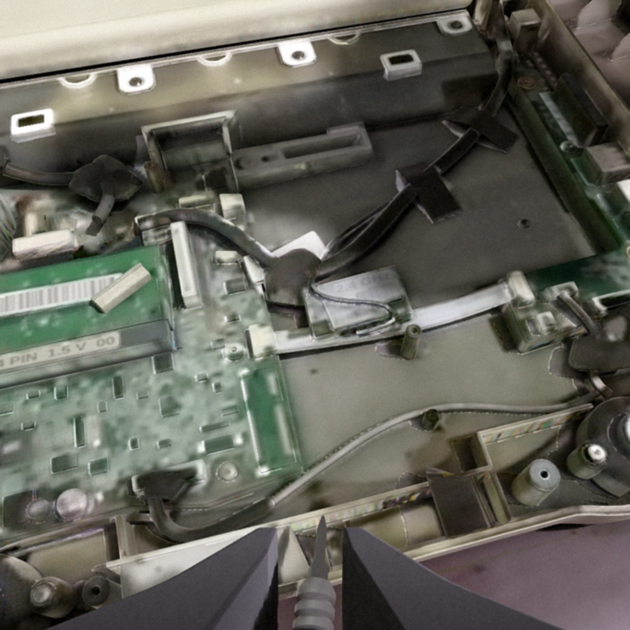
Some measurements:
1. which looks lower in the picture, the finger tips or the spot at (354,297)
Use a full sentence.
The finger tips are lower in the picture.
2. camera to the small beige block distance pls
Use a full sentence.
The small beige block is at a depth of 17.4 cm.
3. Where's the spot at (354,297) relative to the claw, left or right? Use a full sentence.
The spot at (354,297) is positioned to the gripper's right.
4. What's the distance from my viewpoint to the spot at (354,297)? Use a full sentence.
Looking through the camera, the spot at (354,297) is about 18.1 cm away.
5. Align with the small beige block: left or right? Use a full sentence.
Aligning the TCP with the small beige block requires a shift to the left.
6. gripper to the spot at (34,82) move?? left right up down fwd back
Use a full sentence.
The gripper-frame move from the fingertips to the spot at (34,82) is 10.0 cm left, 9.6 cm up and 14.9 cm forward.
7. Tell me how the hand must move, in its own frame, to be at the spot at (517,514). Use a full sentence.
In the end effector's own frame, reaching the spot at (517,514) takes a move of 5.3 cm right, 2.7 cm down and 6.7 cm forward.
